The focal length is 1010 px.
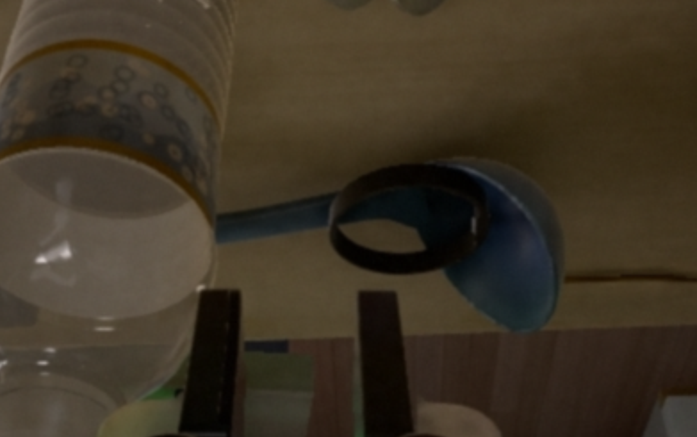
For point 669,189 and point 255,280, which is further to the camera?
point 255,280

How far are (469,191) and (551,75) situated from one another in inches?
2.11

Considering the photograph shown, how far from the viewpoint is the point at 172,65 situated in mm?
255

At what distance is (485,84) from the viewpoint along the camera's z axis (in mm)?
392

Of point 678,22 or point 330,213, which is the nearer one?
point 678,22

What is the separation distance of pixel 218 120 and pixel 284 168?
15.2 centimetres

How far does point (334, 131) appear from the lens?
16.02 inches

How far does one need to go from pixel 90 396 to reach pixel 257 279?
0.889ft

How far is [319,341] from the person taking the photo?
2067 millimetres

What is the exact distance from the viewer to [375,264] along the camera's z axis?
1.415 feet

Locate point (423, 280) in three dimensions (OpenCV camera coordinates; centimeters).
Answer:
(3.5, 2.9, 47.8)

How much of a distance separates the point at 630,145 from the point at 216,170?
21.7 centimetres

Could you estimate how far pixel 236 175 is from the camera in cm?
42.4

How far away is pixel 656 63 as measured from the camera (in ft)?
1.269

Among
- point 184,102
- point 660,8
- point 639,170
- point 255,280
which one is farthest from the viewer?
point 255,280

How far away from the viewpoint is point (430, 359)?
2123 mm

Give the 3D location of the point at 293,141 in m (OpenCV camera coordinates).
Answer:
(-0.022, -0.031, 0.410)

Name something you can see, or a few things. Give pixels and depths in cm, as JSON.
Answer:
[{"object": "clear plastic water bottle", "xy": [65, 163], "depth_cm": 21.8}]
